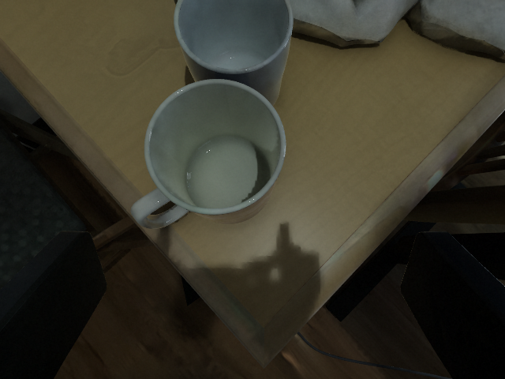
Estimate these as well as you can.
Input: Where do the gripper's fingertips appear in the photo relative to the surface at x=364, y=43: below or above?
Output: The gripper's fingertips appear below the surface at x=364, y=43 in the photo.
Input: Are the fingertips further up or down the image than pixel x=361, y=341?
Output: The fingertips are further up in the image.
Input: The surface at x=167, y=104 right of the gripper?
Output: no
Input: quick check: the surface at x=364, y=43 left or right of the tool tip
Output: I'd say right.
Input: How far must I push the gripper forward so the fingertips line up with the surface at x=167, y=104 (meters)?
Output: Around 0.089 metres forward.
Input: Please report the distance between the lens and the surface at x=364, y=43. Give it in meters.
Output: Roughly 0.261 metres from the viewpoint.
